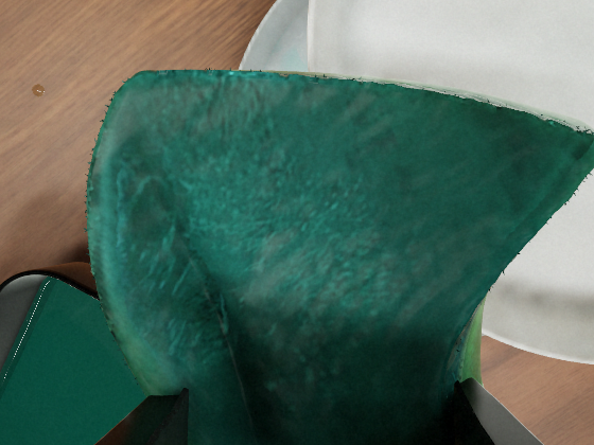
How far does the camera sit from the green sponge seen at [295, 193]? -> roughly 7.5 cm
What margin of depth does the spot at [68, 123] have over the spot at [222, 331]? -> roughly 18.6 cm
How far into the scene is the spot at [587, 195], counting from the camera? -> roughly 16.4 cm
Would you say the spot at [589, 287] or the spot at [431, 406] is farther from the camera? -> the spot at [589, 287]
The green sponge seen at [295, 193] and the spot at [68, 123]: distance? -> roughly 22.9 cm
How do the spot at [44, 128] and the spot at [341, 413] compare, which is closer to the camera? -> the spot at [341, 413]
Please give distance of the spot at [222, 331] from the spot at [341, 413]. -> roughly 2.2 cm
